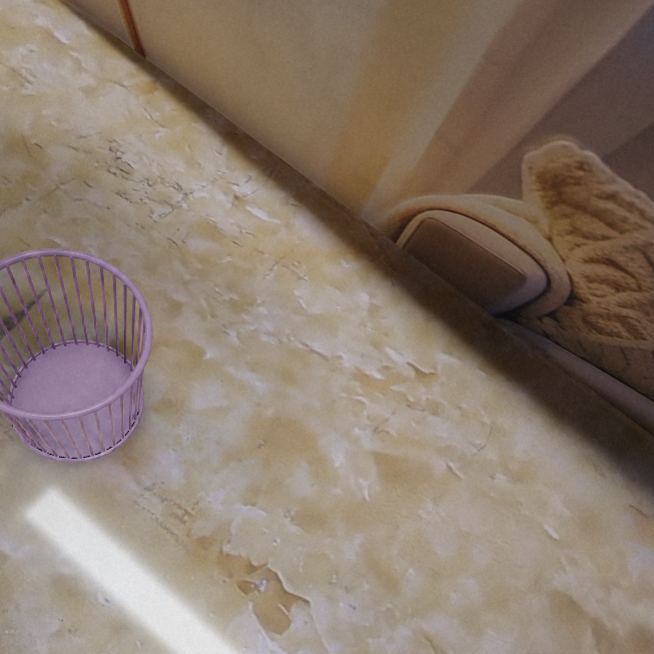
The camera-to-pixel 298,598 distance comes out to 26.1 cm.
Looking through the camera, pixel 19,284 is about 27.6 cm away.
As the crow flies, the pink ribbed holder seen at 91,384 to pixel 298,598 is 17.9 cm.
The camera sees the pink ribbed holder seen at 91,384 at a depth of 26.4 cm.
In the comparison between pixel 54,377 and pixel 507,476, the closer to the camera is pixel 54,377.
